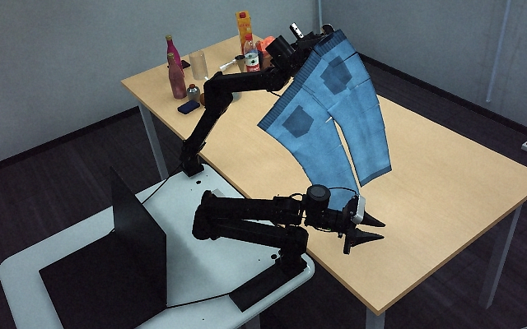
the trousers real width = 0.3 m.
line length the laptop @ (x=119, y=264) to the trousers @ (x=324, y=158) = 0.7 m.
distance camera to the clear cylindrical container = 2.4 m.
